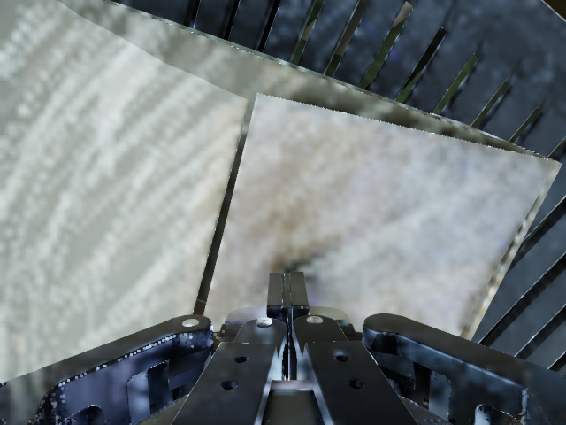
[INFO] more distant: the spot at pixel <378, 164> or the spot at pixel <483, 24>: The spot at pixel <483, 24>.
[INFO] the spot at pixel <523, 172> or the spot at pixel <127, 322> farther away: The spot at pixel <127, 322>.
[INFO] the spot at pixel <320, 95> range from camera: 141 mm.
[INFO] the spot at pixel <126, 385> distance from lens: 81 mm.
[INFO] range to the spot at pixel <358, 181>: 137 mm.
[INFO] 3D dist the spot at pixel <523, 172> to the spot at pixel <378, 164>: 51 mm.
